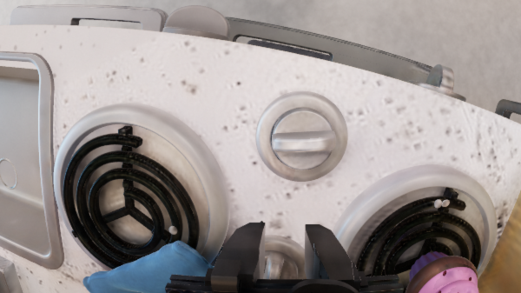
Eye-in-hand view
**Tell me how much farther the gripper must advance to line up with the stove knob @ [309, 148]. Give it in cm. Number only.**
1.7

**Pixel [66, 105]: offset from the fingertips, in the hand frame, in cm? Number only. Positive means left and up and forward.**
[15.0, 7.4, 3.6]

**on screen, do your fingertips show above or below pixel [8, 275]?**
above

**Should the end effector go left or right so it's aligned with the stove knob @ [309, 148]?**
right

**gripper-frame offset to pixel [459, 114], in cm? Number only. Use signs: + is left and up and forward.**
[-11.3, 6.5, 3.9]

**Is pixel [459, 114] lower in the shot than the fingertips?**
no

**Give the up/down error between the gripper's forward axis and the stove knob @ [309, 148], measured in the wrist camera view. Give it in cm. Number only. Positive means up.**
4.7

